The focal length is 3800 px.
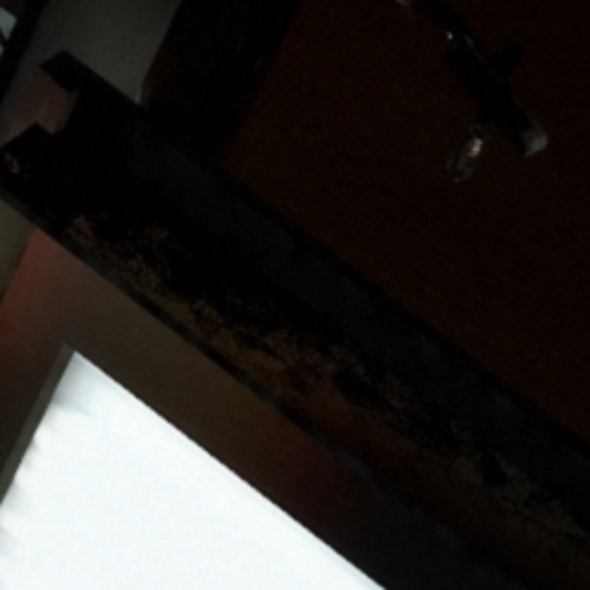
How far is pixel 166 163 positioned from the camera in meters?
3.31

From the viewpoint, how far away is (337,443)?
3200mm

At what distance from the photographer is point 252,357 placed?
3.22 meters

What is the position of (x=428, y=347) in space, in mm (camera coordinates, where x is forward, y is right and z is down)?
(3245, 114, 45)

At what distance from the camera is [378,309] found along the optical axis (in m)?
3.26

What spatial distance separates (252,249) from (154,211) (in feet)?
0.30

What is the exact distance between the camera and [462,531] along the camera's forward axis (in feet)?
10.43

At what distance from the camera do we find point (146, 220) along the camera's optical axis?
3294 millimetres

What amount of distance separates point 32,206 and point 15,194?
0.71 inches

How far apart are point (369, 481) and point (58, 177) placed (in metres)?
0.39

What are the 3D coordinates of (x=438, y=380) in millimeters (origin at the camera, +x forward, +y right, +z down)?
(3255, 123, 74)

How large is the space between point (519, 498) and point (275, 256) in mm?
297

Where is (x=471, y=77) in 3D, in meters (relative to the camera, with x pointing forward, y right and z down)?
(4.686, 0.217, -0.267)

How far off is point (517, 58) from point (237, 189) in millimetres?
1645

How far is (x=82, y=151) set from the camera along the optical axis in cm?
332.8

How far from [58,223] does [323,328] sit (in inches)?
9.69

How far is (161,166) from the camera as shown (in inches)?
130.44

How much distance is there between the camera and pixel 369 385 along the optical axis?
3.25 meters
